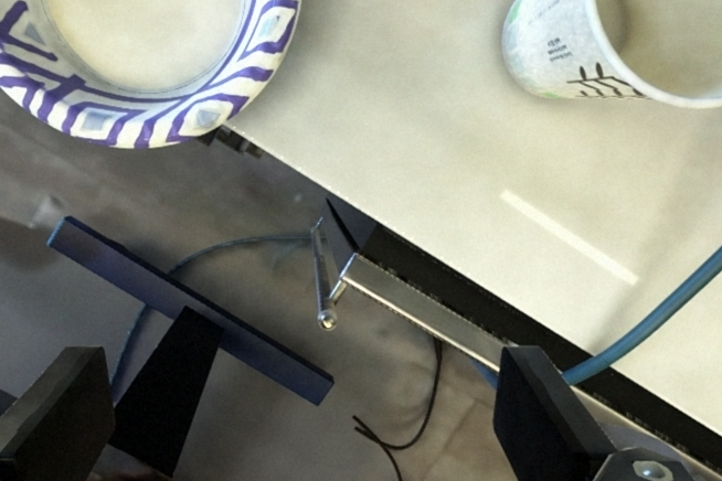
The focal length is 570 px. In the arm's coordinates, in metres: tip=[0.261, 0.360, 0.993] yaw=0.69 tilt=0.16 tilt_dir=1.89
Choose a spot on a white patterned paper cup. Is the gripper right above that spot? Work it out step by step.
White patterned paper cup: at (629, 1)
Where the gripper would land: (294, 183)
Error right in the picture ≈ 0.163 m
Error up in the picture ≈ 0.122 m
Picture right, in the arm's axes = (cos(yaw), sin(yaw)) = (cos(0.69), sin(0.69)) = (0.771, 0.637)
Picture up, in the arm's axes = (-sin(yaw), cos(yaw)) = (-0.637, 0.771)
Move = error right · picture right + error up · picture up = 0.163 · (0.771, 0.637) + 0.122 · (-0.637, 0.771) = (0.048, 0.198) m
New position = tip + move = (0.261, 0.360) + (0.048, 0.198) = (0.309, 0.558) m
Distance to move = √(0.048² + 0.198²) = 0.204 m
Lined up (within 0.02 m)? 0.204 ≥ 0.02, so no
